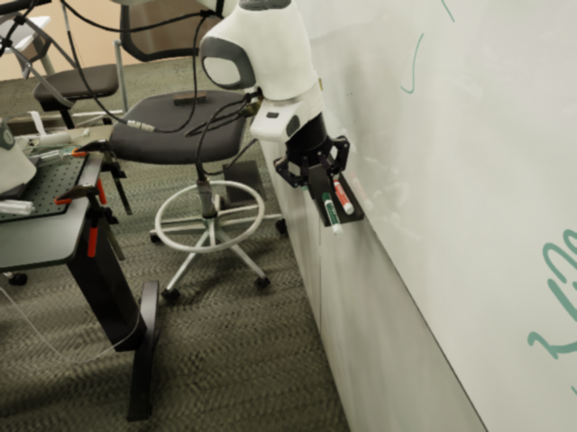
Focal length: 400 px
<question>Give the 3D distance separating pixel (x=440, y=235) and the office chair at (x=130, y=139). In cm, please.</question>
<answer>115.9cm.</answer>
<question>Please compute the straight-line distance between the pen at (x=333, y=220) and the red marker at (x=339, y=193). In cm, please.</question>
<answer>9.0cm.</answer>
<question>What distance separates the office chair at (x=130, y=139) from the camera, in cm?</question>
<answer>135.7cm.</answer>
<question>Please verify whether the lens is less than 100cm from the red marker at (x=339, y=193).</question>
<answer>Yep.</answer>
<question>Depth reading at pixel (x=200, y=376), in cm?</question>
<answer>151.1cm.</answer>
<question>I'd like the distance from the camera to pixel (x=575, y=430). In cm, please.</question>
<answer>32.7cm.</answer>
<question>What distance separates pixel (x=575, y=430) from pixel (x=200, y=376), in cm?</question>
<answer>137.9cm.</answer>
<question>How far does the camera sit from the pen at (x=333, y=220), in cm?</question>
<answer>76.8cm.</answer>
